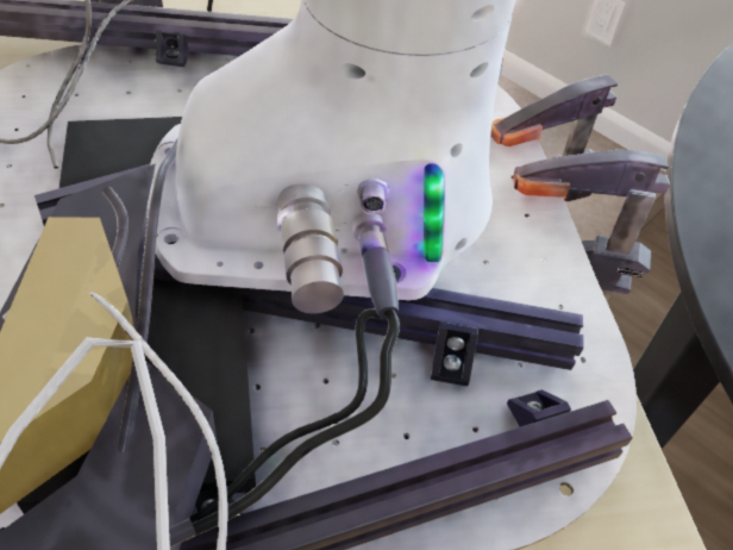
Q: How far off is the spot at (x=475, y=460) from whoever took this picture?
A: 404 millimeters.
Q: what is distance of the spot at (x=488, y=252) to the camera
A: 529 millimeters.
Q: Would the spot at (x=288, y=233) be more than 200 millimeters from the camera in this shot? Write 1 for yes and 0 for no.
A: 1
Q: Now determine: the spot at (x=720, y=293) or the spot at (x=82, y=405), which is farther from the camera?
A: The spot at (x=720, y=293).
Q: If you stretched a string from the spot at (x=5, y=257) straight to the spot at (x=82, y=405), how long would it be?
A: 199 millimeters.
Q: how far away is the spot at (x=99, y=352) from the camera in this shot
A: 342 millimeters.
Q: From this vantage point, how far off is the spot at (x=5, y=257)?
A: 491 millimeters.
